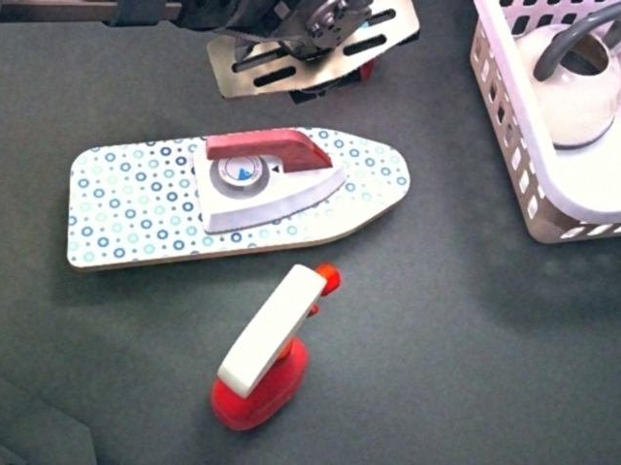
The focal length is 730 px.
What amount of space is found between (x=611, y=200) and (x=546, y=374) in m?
0.153

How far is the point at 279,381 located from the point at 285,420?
0.249ft

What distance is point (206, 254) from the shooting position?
0.573 m

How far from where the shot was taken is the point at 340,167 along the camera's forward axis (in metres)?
0.594

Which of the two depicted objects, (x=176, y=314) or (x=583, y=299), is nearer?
(x=176, y=314)

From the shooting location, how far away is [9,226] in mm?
601

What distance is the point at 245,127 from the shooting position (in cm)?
67.3

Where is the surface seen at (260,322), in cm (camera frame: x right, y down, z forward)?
(-3.0, 5.5, 44.1)

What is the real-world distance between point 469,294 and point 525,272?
5.8cm

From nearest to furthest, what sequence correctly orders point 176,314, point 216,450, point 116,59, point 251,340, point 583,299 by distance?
point 251,340, point 216,450, point 176,314, point 583,299, point 116,59

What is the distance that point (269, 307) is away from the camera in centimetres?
44.5

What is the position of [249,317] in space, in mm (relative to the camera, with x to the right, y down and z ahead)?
(-49, 69, 588)

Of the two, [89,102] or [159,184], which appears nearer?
[159,184]

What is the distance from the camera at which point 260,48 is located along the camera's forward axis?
0.521 m

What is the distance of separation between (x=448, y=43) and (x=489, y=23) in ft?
0.423

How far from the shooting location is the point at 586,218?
0.547 meters

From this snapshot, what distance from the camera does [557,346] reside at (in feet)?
1.994
